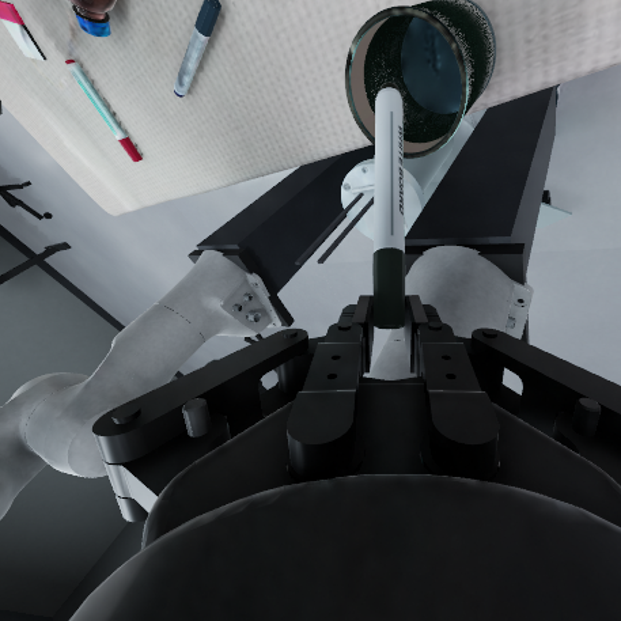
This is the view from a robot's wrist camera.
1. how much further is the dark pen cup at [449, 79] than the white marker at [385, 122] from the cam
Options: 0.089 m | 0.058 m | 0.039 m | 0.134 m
0.089 m
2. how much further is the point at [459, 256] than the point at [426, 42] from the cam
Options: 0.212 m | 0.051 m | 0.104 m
0.104 m
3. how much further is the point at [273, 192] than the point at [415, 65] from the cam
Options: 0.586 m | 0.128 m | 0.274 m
0.586 m
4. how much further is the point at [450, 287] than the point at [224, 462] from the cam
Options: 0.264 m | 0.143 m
0.264 m
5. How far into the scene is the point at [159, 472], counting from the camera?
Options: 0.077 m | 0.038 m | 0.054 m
0.077 m
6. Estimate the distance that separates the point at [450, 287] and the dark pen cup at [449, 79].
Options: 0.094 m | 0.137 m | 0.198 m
0.198 m
